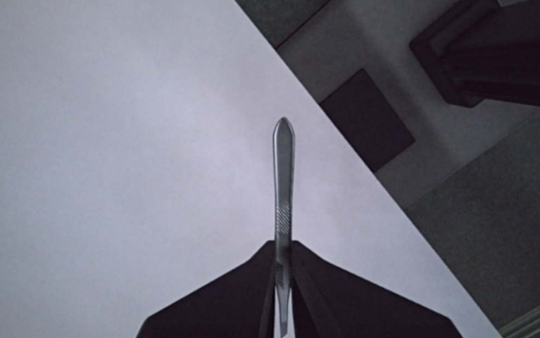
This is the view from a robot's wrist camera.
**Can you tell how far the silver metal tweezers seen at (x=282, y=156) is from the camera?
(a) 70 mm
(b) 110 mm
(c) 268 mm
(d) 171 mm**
b

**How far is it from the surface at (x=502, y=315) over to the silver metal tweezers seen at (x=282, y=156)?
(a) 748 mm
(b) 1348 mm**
b

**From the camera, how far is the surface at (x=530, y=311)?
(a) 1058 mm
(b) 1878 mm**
a

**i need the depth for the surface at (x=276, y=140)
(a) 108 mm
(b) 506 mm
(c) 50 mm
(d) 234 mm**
a

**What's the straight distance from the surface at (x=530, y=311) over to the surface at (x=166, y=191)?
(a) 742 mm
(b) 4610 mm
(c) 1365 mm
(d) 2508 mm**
c

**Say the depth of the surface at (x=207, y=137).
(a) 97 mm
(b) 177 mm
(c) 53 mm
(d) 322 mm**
b

